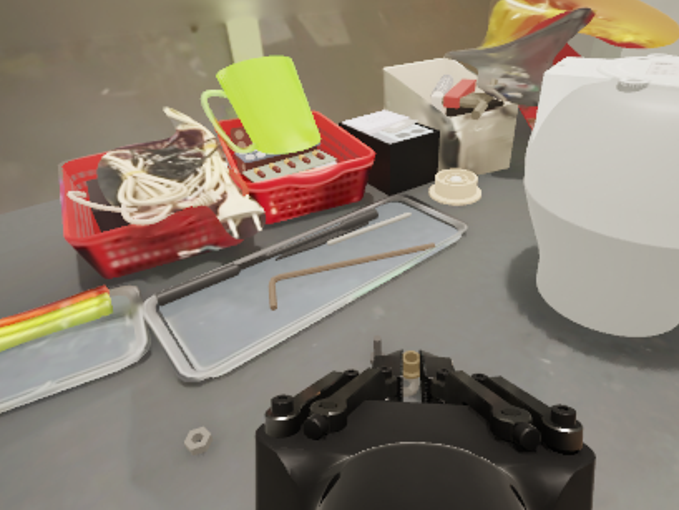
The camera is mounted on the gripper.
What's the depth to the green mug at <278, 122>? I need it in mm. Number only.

442

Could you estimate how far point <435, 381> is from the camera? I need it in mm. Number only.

163

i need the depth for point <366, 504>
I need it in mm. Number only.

76

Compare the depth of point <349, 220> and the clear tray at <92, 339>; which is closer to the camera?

clear tray at <92, 339>

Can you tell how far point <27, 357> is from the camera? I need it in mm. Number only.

282

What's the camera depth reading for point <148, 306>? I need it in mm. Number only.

312

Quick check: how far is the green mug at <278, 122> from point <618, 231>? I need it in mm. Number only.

331

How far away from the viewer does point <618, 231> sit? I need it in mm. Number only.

208

